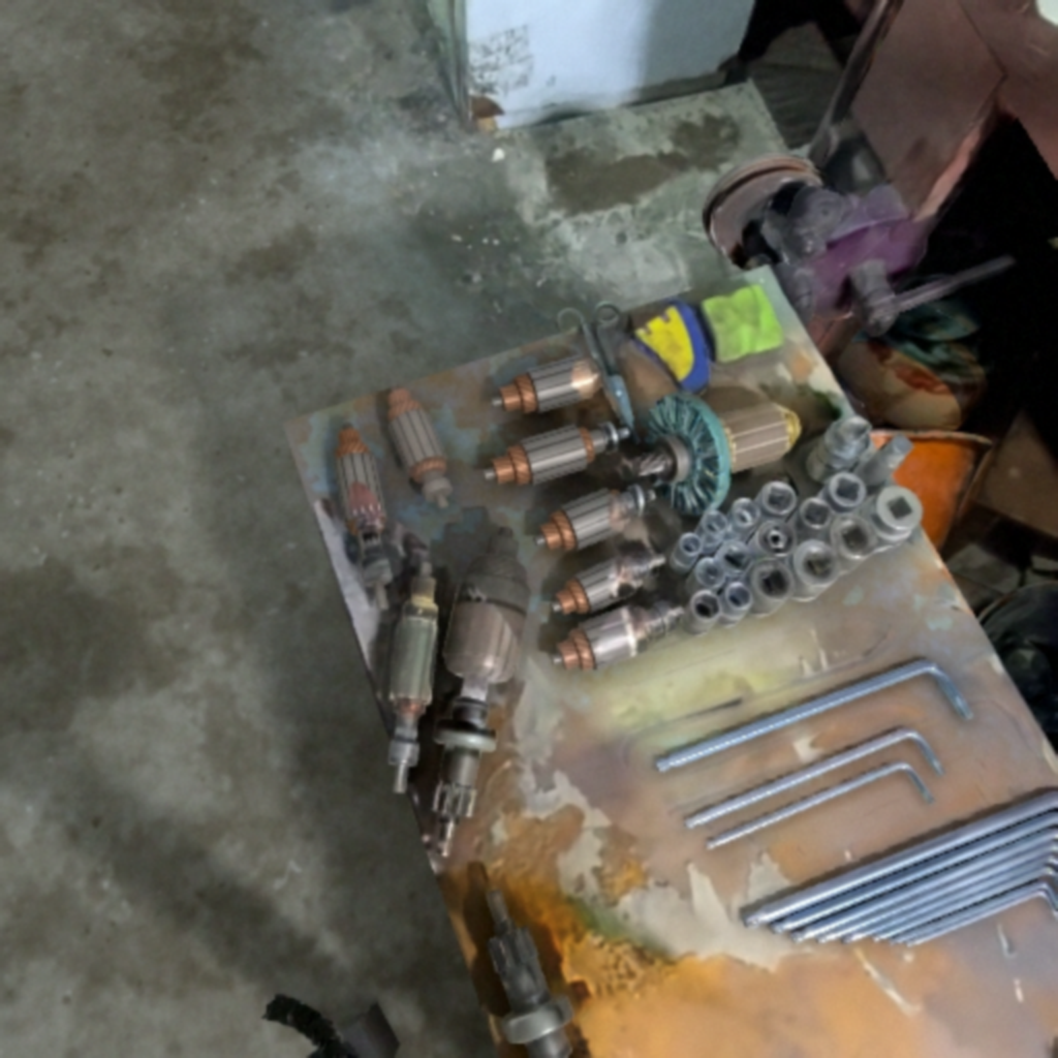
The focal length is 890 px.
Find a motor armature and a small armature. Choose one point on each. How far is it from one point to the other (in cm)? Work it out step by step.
Motor armature: at (356, 517), depth ≈ 58.8 cm
Small armature: at (606, 589), depth ≈ 57.8 cm
Difference in the image plane ≈ 17.0 cm
Depth difference = 58.8 - 57.8 = 1.0 cm
Total distance = √(difference in the image plane² + depth difference²) = √(17.0² + 1.0²) = 17.0 cm
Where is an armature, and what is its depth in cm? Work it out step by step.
Pixel: (492, 627)
Opposite edges: (445, 855), (504, 527)
Size in pixels = √((504 - 445)² + (855 - 527)²) = 333 px
Physical size ≈ 20.2 cm
Distance = focal length × physical size / size in pixels = 890 × 20.2 / 333 = 54.0 cm
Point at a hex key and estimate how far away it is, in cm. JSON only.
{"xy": [980, 831], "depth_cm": 54.8}
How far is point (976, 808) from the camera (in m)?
0.562
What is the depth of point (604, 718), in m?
0.575
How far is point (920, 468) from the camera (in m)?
0.863
